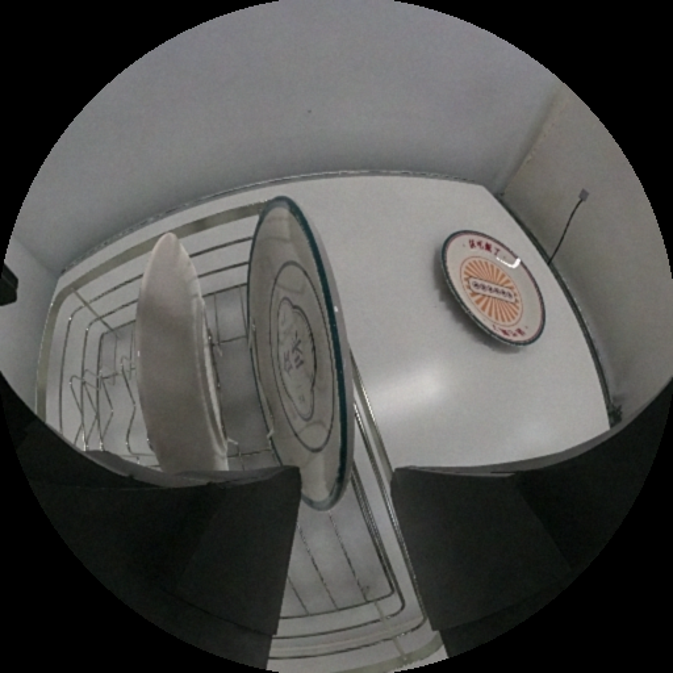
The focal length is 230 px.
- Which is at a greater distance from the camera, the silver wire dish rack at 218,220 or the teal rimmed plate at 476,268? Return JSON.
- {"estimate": "teal rimmed plate"}
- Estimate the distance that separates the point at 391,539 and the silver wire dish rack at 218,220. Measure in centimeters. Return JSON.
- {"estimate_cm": 34.8}
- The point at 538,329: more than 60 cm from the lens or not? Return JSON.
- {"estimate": false}
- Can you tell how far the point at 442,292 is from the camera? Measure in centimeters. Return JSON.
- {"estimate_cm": 29.0}
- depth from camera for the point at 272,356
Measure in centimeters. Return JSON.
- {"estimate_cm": 19.2}
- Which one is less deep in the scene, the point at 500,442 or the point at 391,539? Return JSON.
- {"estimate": "point at 391,539"}
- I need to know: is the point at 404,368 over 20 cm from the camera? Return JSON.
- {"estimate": true}
